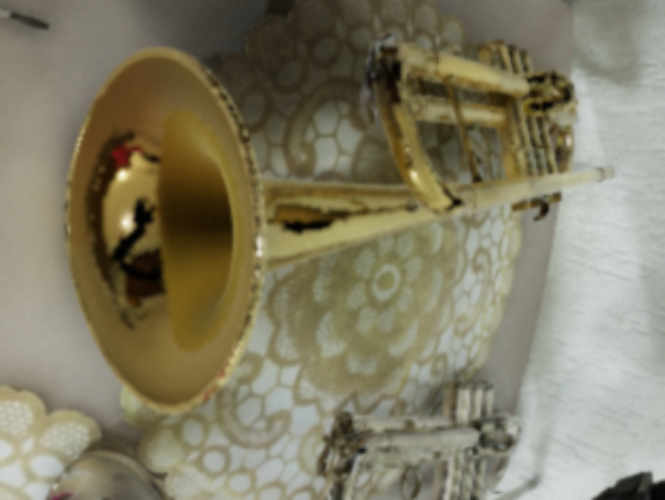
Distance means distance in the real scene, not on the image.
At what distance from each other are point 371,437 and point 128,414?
0.421 feet

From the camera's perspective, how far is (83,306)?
0.725 feet

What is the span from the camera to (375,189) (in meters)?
0.273

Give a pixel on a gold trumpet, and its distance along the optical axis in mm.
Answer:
[202, 263], 227 mm

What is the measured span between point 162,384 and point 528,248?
0.409m

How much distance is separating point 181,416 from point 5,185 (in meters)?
0.151

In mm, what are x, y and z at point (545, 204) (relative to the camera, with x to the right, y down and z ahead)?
(135, -24, 348)

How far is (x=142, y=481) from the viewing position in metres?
0.210

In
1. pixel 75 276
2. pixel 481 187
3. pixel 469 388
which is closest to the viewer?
pixel 75 276

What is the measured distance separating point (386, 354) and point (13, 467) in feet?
0.810

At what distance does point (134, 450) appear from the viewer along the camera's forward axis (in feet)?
0.904

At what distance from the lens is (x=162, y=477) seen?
0.958 feet

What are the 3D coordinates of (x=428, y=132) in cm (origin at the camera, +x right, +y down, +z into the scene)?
(6.6, -7.6, 37.6)

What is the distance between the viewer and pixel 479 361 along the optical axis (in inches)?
19.39

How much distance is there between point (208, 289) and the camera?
0.217 metres

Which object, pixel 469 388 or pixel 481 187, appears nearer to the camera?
pixel 481 187

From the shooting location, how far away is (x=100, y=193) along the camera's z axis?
0.705 feet

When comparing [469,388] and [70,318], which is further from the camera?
[469,388]
